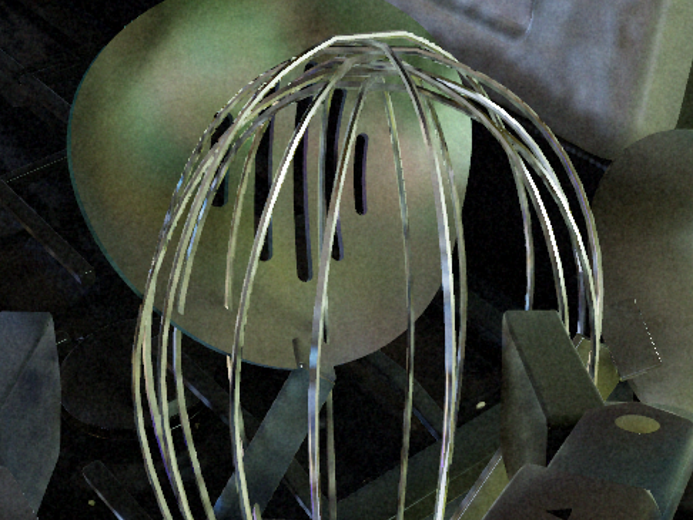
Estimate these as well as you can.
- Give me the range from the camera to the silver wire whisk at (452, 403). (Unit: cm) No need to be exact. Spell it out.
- twenty centimetres
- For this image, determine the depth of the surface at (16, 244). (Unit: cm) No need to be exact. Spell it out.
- seventy centimetres
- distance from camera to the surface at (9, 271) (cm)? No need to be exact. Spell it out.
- sixty-eight centimetres
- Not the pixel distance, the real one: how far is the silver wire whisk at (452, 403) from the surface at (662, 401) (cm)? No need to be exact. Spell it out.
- five centimetres
